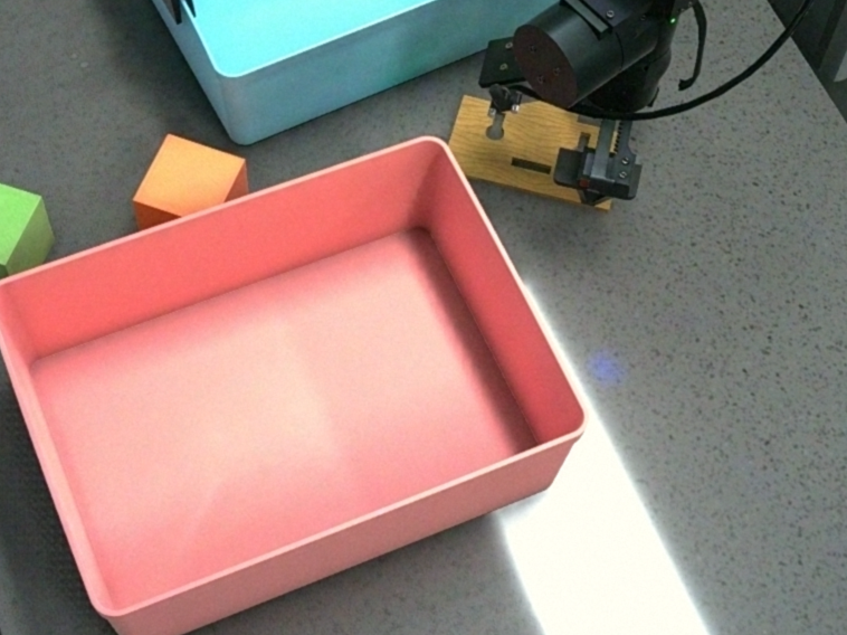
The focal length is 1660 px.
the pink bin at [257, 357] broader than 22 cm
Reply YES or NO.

YES.

